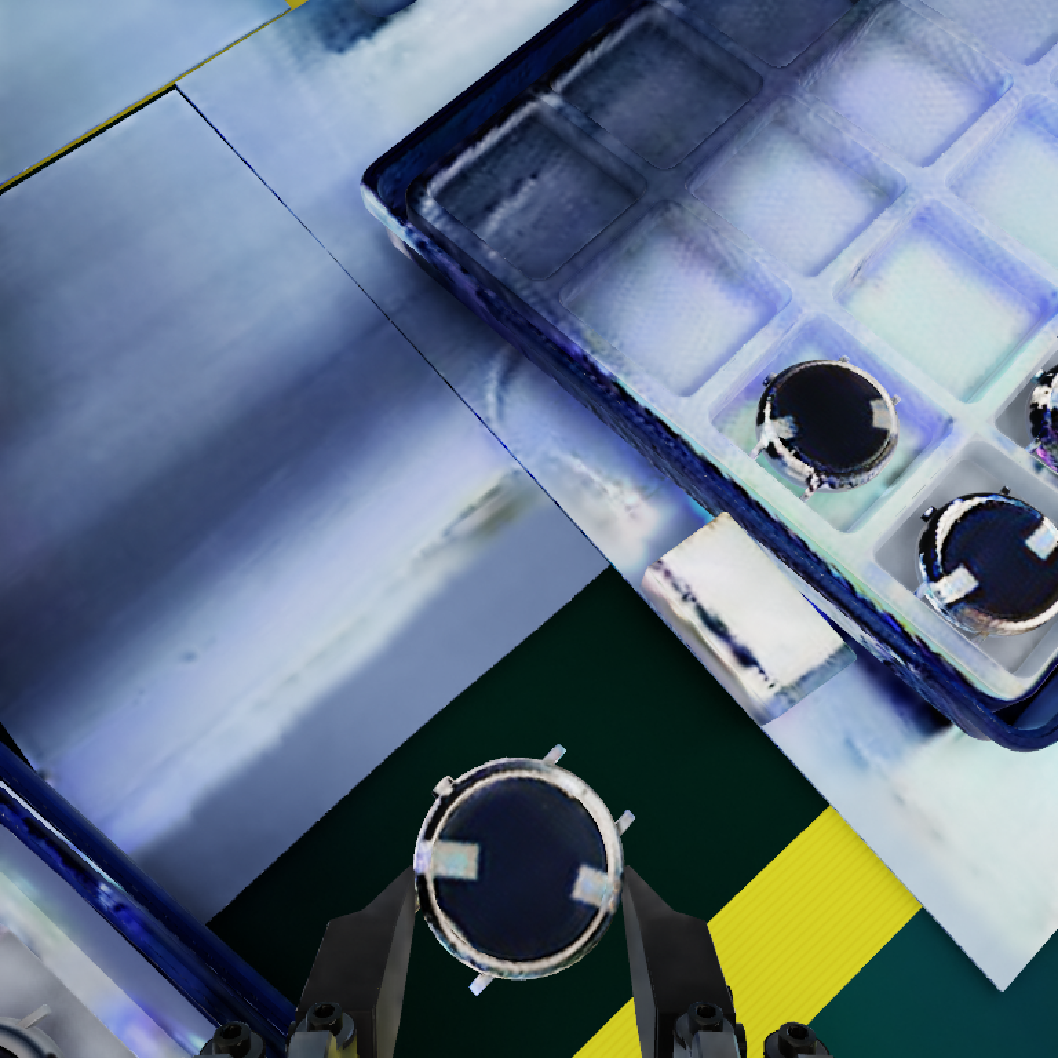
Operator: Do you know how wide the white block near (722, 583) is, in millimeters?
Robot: ~38 millimeters
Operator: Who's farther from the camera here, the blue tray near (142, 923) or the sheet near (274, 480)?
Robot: the sheet
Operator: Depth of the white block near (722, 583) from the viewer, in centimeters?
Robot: ~28 centimeters
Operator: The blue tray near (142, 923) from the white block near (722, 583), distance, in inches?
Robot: ~7 inches
